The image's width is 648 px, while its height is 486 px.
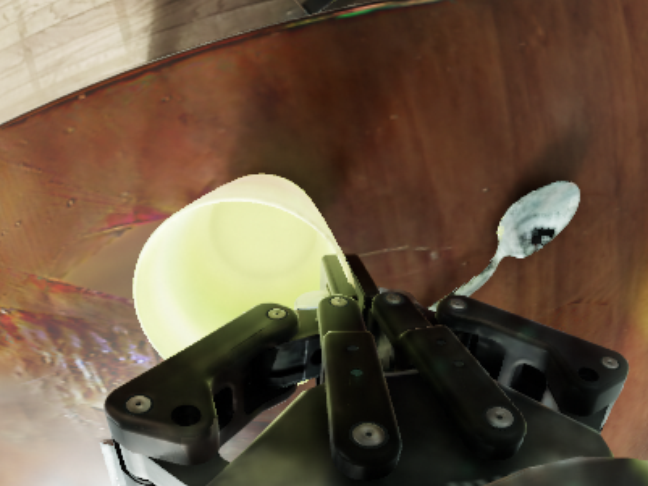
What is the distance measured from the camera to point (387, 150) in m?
0.22

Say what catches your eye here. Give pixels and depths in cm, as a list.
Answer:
- silver spoon (521, 223): 23.7 cm

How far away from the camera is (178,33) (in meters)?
0.88

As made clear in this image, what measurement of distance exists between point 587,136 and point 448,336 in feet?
0.63

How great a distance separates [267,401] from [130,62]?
3.271ft

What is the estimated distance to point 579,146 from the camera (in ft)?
0.74

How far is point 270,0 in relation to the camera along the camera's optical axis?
0.87m

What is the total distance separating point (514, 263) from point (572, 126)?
0.09 meters

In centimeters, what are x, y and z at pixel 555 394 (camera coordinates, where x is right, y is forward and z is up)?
(5.8, 9.6, -3.7)

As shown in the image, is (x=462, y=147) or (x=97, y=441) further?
(x=97, y=441)

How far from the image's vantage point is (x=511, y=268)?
9.79 inches

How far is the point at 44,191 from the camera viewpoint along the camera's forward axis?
22.0 cm

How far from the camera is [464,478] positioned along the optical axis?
2.69 inches

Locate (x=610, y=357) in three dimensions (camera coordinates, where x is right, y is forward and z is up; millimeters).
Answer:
(75, 97, -30)

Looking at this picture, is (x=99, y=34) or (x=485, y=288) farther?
(x=99, y=34)

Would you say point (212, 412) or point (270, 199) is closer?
point (212, 412)

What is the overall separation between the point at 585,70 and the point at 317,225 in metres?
0.19

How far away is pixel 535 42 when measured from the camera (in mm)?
204
